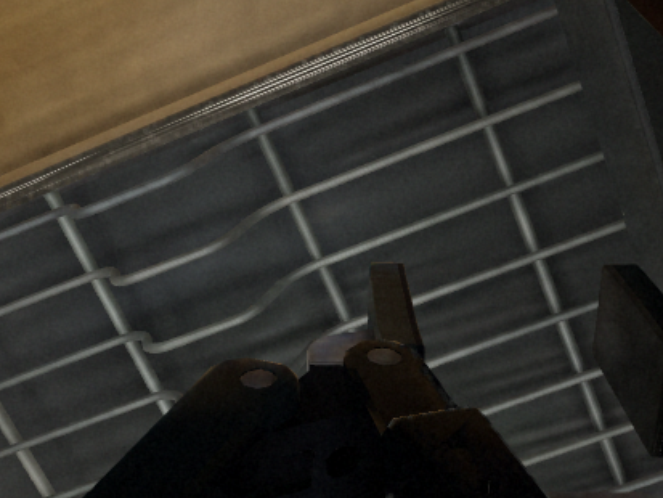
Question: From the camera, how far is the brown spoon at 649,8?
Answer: Somewhere near 269 millimetres.

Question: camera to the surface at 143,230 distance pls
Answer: Close to 366 millimetres.

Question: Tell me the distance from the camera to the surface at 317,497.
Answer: That's 120 millimetres.

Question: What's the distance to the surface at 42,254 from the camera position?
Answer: Roughly 376 millimetres from the viewpoint.

